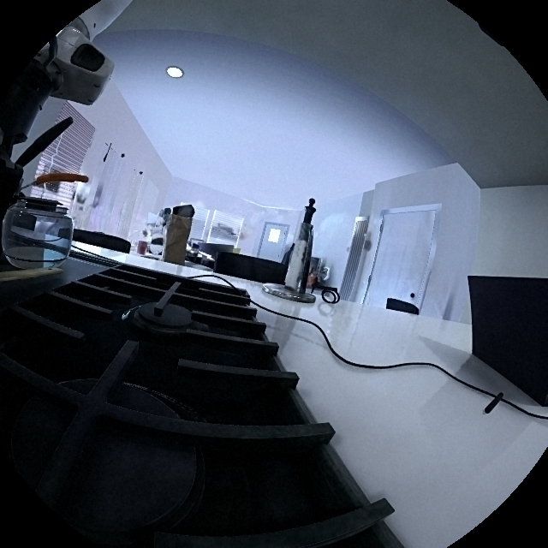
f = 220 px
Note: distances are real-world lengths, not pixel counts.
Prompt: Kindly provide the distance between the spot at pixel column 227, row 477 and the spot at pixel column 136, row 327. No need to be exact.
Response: Roughly 9 inches

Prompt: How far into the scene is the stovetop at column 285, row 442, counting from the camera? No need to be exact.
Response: Roughly 4 inches

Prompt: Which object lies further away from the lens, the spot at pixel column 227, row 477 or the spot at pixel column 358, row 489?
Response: The spot at pixel column 227, row 477

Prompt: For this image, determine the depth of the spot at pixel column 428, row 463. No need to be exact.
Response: Roughly 4 inches

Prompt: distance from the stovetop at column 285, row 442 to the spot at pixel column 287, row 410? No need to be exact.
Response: Roughly 2 inches

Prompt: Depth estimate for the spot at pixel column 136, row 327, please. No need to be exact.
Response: Roughly 10 inches

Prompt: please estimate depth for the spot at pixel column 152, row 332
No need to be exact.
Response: Roughly 10 inches

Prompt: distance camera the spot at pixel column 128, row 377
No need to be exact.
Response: Roughly 6 inches

